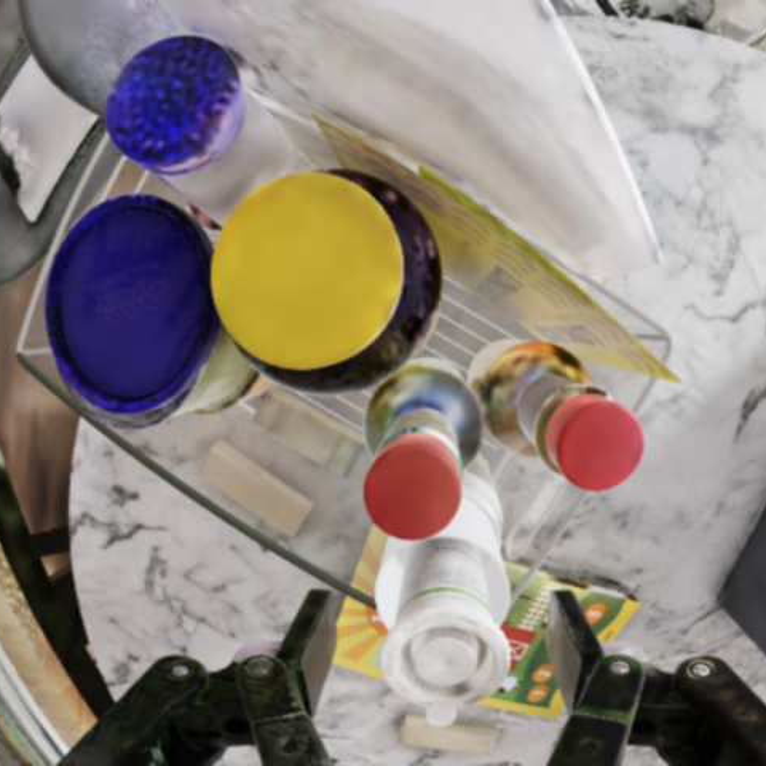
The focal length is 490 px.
**Which one are the fingertips closer to: the blue lid at 130,270 or the yellow package at 481,257?
(A) the yellow package
(B) the blue lid**
(A)

**Work out how the tool tip must move in its own frame to touch pixel 631,67.
(A) right 13cm, up 28cm and forward 16cm
(B) right 13cm, down 28cm and forward 16cm
(C) left 13cm, down 28cm and forward 16cm
(D) left 13cm, up 28cm and forward 16cm**
(A)

**Tell me the horizontal and vertical moves to align the end effector with pixel 75,230.
(A) right 15cm and up 13cm
(B) left 15cm and down 13cm
(C) left 15cm and up 13cm
(D) right 15cm and down 13cm**
(C)

